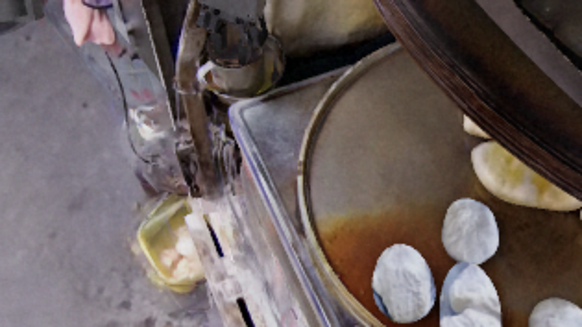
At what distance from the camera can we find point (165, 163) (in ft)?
6.075

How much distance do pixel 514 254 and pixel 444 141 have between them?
20.1 cm

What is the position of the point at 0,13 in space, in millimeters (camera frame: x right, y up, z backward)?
(-335, 174, -835)

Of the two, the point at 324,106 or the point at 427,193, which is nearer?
the point at 427,193

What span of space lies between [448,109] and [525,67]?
1.684ft

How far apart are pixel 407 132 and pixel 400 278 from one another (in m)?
0.249

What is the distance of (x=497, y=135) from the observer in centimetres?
58.9

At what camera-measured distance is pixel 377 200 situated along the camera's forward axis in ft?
3.233

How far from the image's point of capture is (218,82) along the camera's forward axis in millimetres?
1148

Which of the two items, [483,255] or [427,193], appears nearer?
[483,255]

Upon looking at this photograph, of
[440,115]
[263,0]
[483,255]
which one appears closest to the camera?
[483,255]

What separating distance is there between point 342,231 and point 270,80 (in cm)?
35.4

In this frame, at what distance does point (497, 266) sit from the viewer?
92.2 cm

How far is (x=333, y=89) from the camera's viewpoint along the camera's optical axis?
108.0cm

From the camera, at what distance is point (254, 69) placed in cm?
111.4

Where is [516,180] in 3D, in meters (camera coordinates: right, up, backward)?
(0.317, -0.024, -0.971)

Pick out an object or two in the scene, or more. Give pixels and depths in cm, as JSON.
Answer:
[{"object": "round brown griddle pan", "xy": [383, 187], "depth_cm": 99.7}, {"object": "metal dish", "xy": [278, 67], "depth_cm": 121.2}]

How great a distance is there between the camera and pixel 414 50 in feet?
2.052
